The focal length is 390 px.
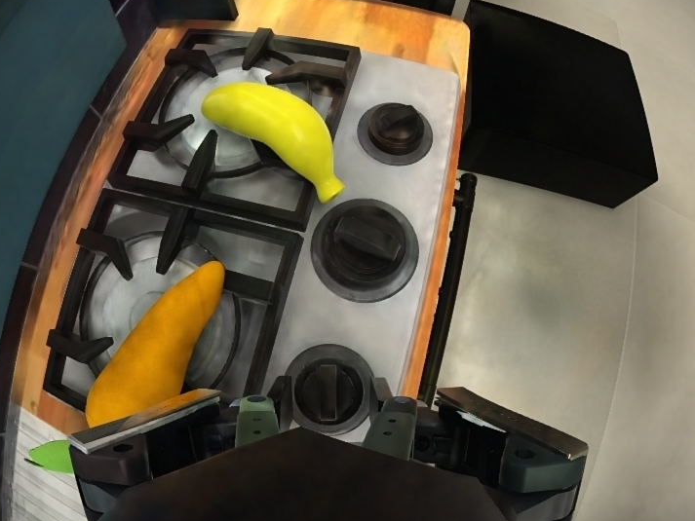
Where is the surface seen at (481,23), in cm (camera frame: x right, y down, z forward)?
(31.4, -55.7, 76.2)

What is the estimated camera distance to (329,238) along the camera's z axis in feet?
0.677

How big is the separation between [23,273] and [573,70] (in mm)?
1038

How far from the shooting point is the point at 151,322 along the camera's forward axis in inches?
6.21

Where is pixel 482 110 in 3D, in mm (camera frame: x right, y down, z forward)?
(264, -295, 696)

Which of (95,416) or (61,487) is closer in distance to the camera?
(95,416)

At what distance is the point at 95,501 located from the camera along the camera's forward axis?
0.072 m

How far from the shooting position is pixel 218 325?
0.201m

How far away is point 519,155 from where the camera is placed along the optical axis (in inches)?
29.51

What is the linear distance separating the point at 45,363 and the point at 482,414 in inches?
10.81

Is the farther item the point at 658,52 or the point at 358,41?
the point at 658,52

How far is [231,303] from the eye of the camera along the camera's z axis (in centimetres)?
20.8

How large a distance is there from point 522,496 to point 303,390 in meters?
0.128

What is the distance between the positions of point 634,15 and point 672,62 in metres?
0.264

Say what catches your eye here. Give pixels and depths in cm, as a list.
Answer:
- yellow banana (270, 112): 17.7 cm
- orange toy vegetable (168, 326): 15.9 cm
- stove knob (325, 401): 17.5 cm
- black box (591, 146): 68.6 cm

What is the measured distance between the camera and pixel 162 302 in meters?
0.163

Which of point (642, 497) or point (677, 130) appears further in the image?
point (677, 130)

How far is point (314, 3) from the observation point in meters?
0.286
